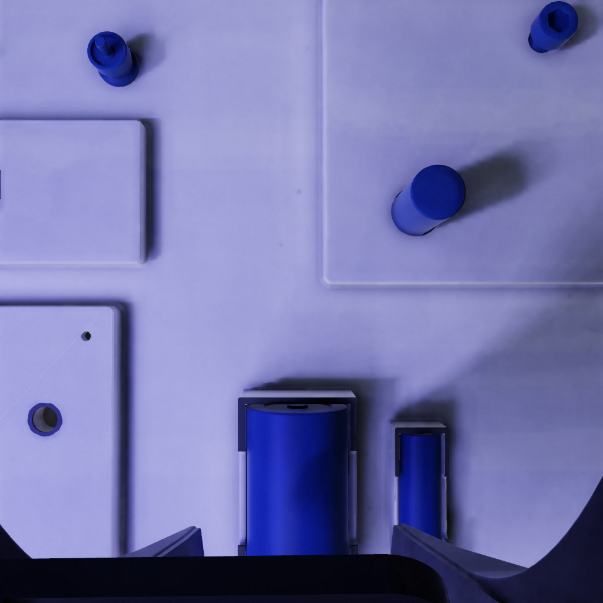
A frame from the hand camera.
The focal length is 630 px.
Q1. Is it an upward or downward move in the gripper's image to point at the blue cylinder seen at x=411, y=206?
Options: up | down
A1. up

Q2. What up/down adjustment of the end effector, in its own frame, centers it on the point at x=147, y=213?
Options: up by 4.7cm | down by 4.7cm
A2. up by 4.7cm

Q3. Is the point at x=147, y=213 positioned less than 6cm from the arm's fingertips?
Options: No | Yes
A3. No

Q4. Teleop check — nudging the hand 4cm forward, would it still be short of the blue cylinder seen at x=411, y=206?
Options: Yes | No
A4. Yes

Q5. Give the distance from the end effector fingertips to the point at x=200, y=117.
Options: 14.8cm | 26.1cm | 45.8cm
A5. 14.8cm

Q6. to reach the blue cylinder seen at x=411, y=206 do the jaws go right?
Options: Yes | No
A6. Yes

